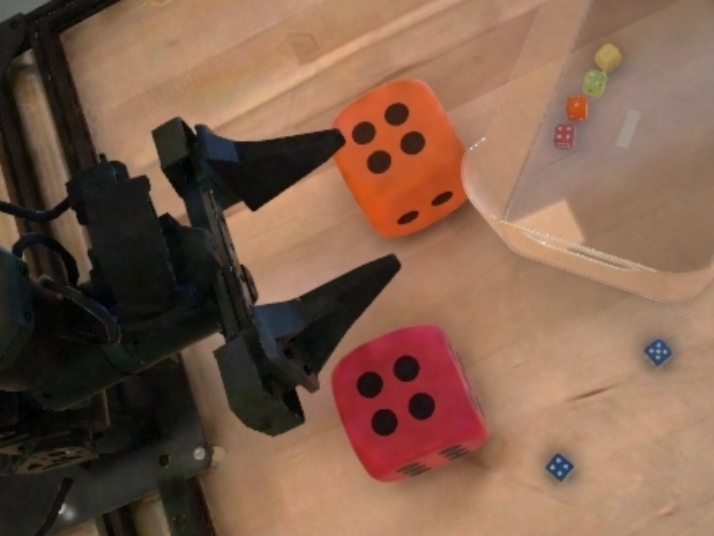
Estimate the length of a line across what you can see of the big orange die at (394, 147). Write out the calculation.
True span ≈ 10.3 cm
Endpoints: (366, 94), (434, 220)
Apparent span = √((434 - 366)² + (220 - 94)²) = 143 px
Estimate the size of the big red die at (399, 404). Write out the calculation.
True span ≈ 8.9 cm
Endpoints: (344, 427), (468, 377)
Apparent span = √((468 - 344)² + (427 - 377)²) = 134 px
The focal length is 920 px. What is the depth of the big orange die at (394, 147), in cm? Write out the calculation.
Distance = focal length × true span / apparent span = 920 × 10.3 / 143 = 66.3 cm
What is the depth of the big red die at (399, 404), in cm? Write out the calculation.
Distance = focal length × true span / apparent span = 920 × 8.9 / 134 = 61.1 cm
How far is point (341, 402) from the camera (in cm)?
57.9
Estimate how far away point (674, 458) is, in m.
0.594
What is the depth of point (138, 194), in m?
0.427
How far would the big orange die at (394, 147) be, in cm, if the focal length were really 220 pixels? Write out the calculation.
Distance = focal length × true span / apparent span = 220 × 10.3 / 143 = 15.8 cm
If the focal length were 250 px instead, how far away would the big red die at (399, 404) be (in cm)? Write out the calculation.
Distance = focal length × true span / apparent span = 250 × 8.9 / 134 = 16.6 cm
